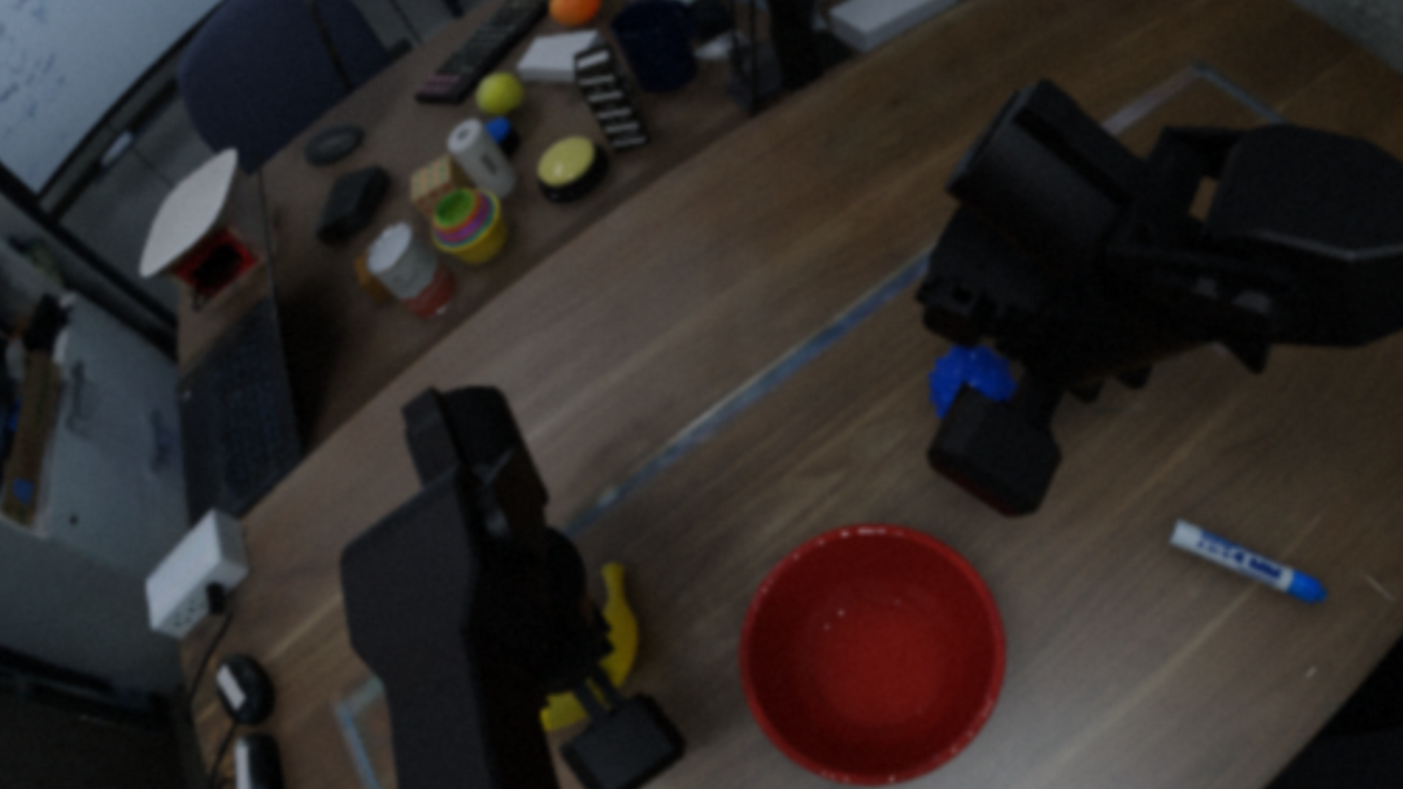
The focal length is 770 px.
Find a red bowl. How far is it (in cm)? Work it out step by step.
Location: (849, 672)
Edge pixels: (738, 655), (1005, 655)
Span in pixels = 1005 − 738 = 267 px
Physical span ≈ 16.3 cm
Depth = focal length × physical span / span in pixels = 770 × 16.3 / 267 = 47.0 cm
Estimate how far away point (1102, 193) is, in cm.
25.9
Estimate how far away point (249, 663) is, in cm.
57.9
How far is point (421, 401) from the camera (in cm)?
32.4
